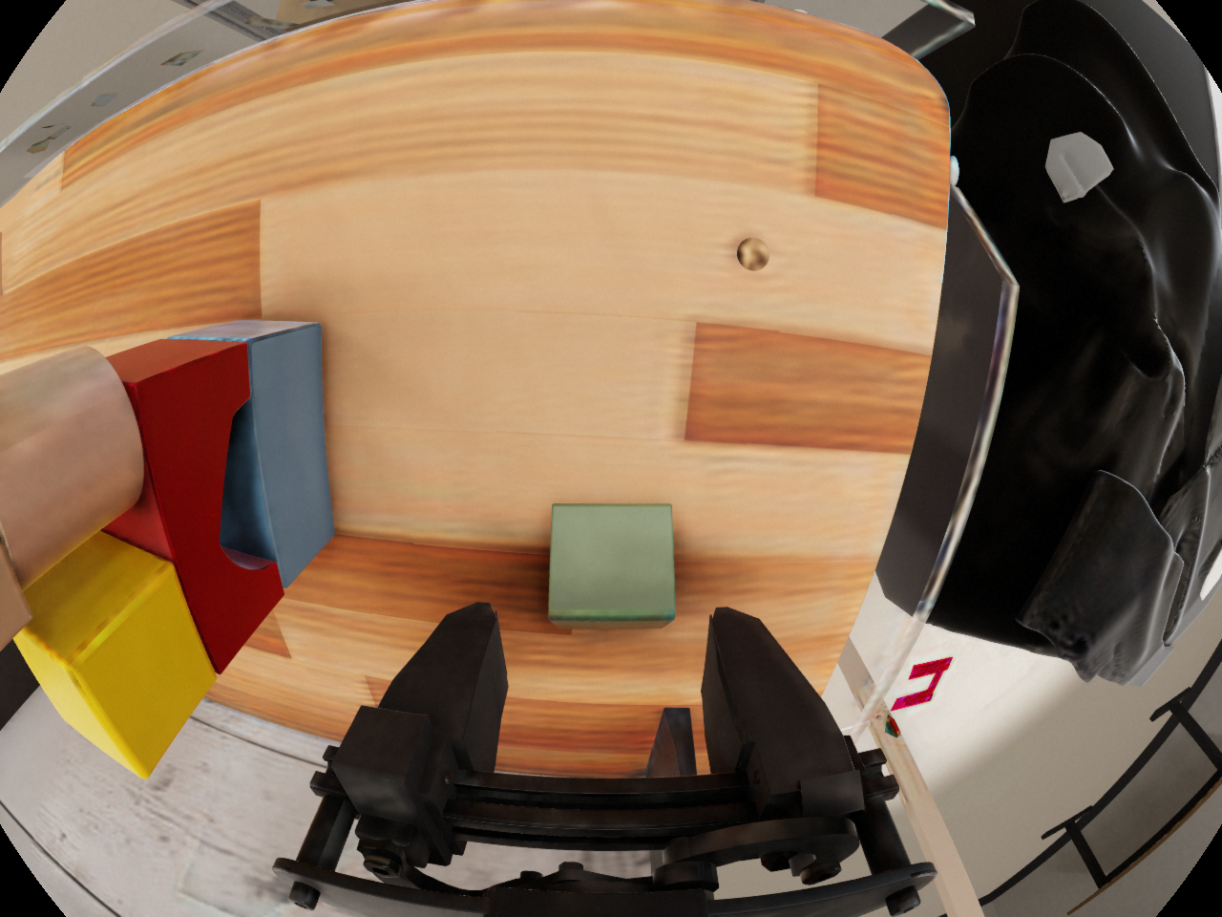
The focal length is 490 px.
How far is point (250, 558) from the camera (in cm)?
9.1
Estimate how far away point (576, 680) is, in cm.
14.3
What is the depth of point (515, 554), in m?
0.126
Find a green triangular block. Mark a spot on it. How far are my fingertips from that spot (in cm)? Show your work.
Where the fingertips would meet: at (604, 646), depth: about 10.5 cm
Green triangular block: at (604, 564), depth: about 11.3 cm
Forward = object depth - fingertip depth = 11.3 - 10.5 = 0.8 cm
Right of the fingertips: about 0.0 cm
Down from the fingertips: about -1.8 cm
Distance = sqrt(forward^2 + right^2 + down^2) = sqrt(0.8^2 + 0.0^2 + (-1.8)^2) = 2.0 cm
